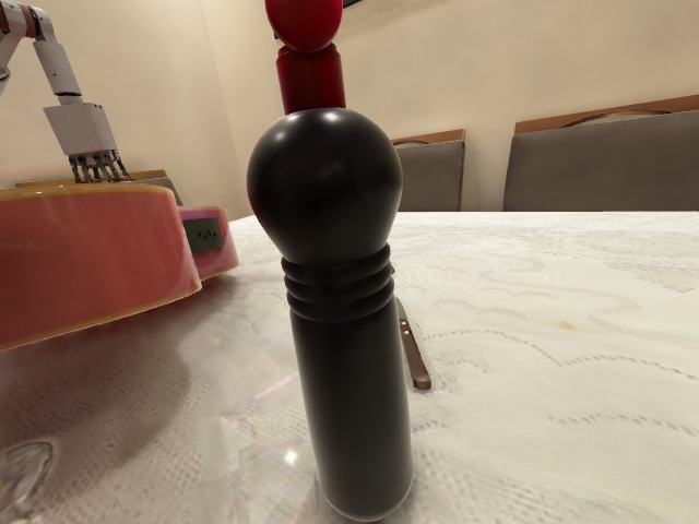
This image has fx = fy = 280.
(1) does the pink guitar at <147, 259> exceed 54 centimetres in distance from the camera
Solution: No.
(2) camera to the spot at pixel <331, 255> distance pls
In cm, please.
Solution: 11.3 centimetres.
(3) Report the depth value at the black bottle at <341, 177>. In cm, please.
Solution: 9.7 centimetres.
